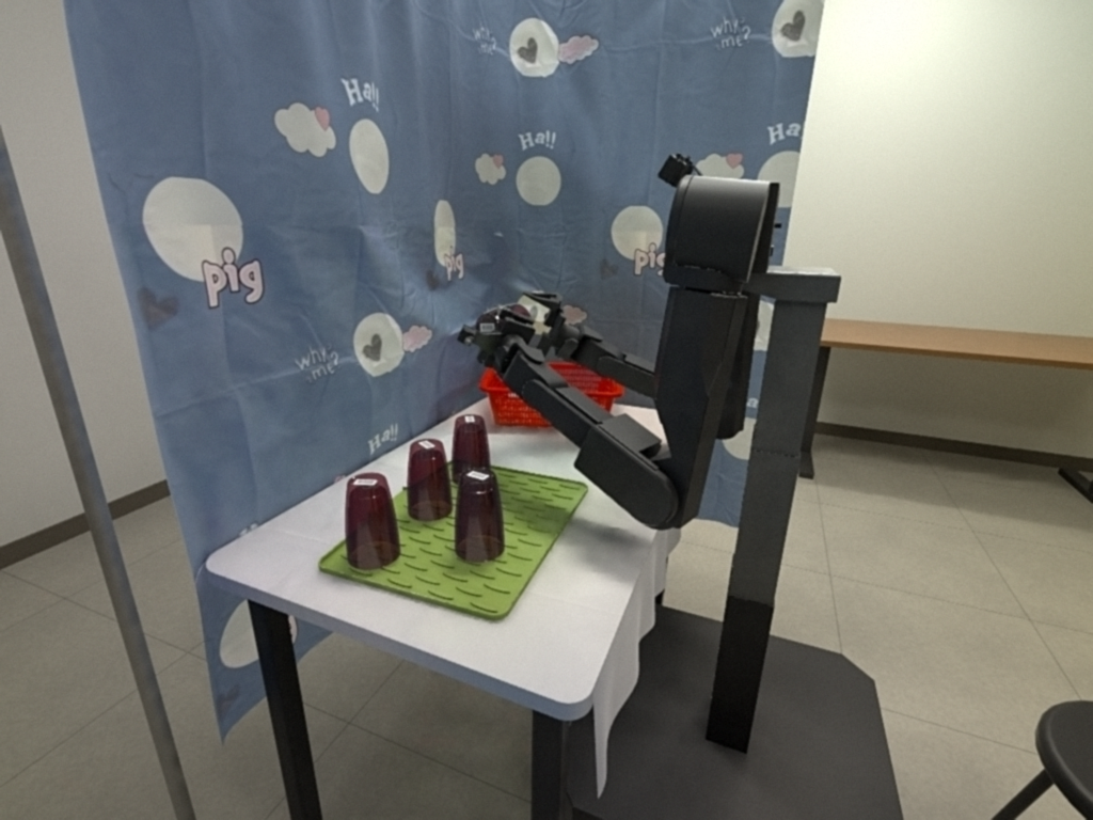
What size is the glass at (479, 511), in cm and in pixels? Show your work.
True span ≈ 13.8 cm
Opposite edges: (479, 467), (479, 562)
Apparent span = 562 - 467 = 95 px
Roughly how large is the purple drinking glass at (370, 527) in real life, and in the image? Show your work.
True span ≈ 13.7 cm
Opposite edges: (367, 473), (374, 569)
Apparent span = sqrt((374 - 367)^2 + (569 - 473)^2) = 96 px
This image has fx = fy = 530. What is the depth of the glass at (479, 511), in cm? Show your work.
Depth = focal length * true span / apparent span = 530 * 13.8 / 95 = 77.0 cm
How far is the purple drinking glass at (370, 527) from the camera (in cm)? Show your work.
Depth = focal length * true span / apparent span = 530 * 13.7 / 96 = 75.6 cm
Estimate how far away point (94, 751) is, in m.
1.287
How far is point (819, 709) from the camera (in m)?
1.156
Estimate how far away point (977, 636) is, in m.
1.707
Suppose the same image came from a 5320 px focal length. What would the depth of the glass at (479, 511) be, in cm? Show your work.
Depth = focal length * true span / apparent span = 5320 * 13.8 / 95 = 772.8 cm
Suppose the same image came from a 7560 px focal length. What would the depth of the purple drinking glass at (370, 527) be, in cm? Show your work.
Depth = focal length * true span / apparent span = 7560 * 13.7 / 96 = 1078.9 cm
